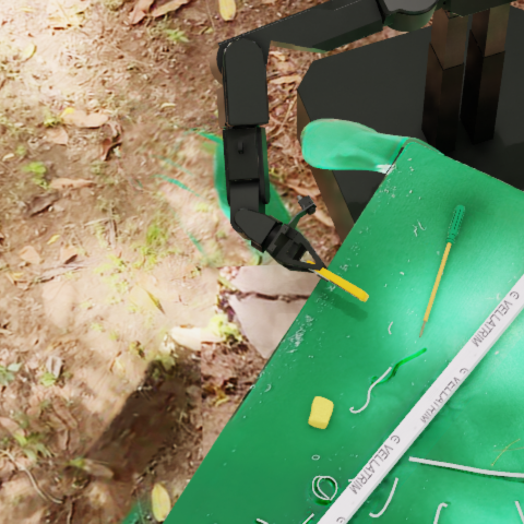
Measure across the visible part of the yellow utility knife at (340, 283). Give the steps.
Physical size ≈ 10.9 cm
Endpoints: (318, 270), (367, 298)
Size in the image = √((367 − 318)² + (298 − 270)²) = 56 px
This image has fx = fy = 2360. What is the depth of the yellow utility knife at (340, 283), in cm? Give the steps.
Depth = focal length × physical size ÷ size in the image = 2360 × 10.9 ÷ 56 = 459.4 cm
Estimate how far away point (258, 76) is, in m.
4.541
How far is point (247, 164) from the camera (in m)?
4.571
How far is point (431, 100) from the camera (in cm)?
524.4
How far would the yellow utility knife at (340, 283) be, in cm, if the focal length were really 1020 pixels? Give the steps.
Depth = focal length × physical size ÷ size in the image = 1020 × 10.9 ÷ 56 = 198.5 cm
